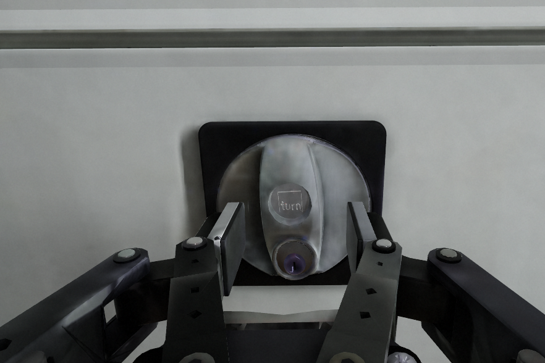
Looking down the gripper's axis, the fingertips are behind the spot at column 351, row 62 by 1 in.
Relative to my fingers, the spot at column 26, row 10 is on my left.
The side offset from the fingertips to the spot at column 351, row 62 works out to 1 in to the right.
